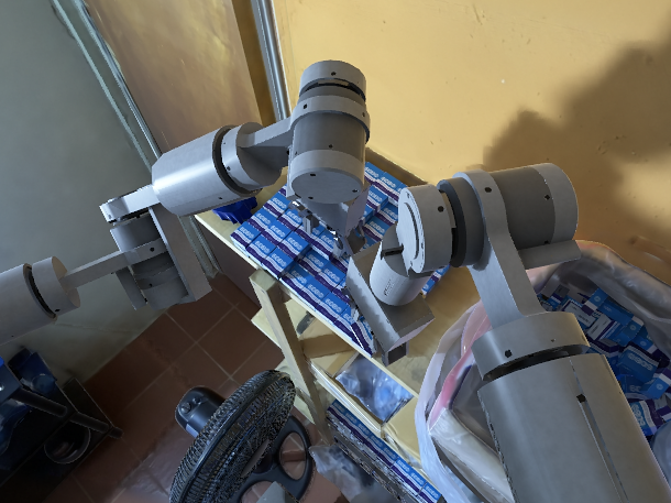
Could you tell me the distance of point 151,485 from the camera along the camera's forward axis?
203.7 centimetres

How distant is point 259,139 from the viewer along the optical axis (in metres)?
0.419

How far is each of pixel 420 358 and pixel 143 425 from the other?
189.0 centimetres

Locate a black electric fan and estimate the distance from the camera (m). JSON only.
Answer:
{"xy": [251, 446], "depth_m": 1.211}

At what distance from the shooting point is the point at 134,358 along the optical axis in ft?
7.627

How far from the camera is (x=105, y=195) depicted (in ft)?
5.773

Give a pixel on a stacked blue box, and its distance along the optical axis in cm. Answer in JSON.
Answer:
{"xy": [275, 231], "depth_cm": 76.2}

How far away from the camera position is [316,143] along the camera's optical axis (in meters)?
0.363

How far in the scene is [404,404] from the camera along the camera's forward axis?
96.3 cm

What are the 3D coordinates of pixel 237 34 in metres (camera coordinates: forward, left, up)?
(0.776, 0.159, 0.351)

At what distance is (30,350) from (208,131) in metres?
1.315

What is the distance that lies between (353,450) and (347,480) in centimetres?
19.9

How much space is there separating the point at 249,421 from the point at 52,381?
3.454ft

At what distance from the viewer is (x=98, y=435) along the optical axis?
6.675 ft

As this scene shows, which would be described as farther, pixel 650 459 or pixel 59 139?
pixel 59 139

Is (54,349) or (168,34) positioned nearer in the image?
(168,34)

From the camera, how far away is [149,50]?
3.704ft

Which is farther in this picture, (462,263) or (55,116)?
(55,116)

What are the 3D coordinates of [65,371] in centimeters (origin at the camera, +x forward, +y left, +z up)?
(211.7, 118.2, -52.5)
